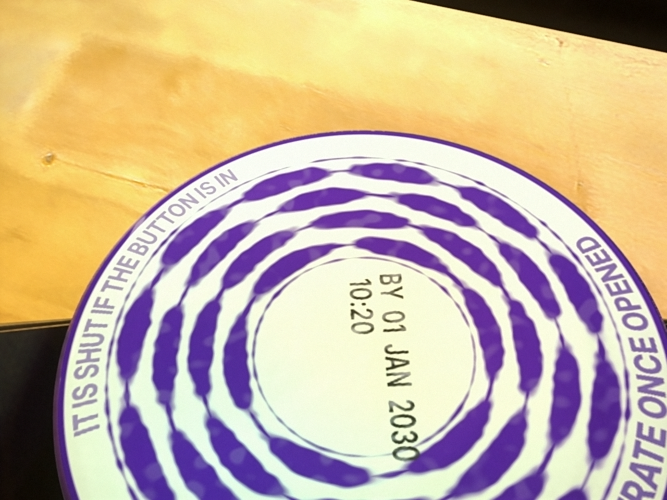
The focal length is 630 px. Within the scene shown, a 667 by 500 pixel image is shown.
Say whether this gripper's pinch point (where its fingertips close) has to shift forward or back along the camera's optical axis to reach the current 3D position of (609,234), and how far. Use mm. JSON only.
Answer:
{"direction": "forward", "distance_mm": 182}

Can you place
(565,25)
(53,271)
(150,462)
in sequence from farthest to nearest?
(565,25), (53,271), (150,462)

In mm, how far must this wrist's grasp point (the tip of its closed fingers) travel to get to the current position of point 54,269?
218

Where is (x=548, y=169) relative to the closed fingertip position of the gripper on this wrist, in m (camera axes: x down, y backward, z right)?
(-0.052, -0.197, 0.098)

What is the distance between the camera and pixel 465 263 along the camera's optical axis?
0.246 feet

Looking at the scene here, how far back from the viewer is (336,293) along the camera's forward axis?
0.07 metres

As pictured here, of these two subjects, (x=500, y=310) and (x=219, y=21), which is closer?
(x=500, y=310)

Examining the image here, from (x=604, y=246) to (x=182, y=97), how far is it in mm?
275

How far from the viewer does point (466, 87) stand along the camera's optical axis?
1.037ft

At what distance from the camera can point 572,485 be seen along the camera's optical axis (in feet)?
0.19

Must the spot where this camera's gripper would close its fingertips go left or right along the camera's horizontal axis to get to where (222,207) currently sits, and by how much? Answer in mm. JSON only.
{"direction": "left", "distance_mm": 17}

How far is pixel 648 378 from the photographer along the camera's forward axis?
64 millimetres

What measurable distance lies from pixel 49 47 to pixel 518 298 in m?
0.33

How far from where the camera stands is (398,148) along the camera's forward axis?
0.08m

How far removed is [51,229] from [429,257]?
0.25 metres

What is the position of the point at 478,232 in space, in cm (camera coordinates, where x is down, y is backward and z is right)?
(-0.2, -7.7, 1.8)

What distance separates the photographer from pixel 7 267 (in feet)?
0.91

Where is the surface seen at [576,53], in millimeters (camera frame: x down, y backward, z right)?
(-101, -324, 125)

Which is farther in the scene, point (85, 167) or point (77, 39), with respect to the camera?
point (77, 39)

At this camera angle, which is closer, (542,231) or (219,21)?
(542,231)

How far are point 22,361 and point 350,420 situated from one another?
0.03 m

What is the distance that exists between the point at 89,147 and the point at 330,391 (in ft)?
0.89

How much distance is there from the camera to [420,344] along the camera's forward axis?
0.07 m

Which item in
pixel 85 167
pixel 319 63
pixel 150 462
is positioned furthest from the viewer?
pixel 319 63

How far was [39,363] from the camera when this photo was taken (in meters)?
0.07

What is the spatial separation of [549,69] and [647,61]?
0.167 ft

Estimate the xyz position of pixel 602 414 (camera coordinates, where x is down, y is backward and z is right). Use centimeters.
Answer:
(1.6, -6.2, 2.7)
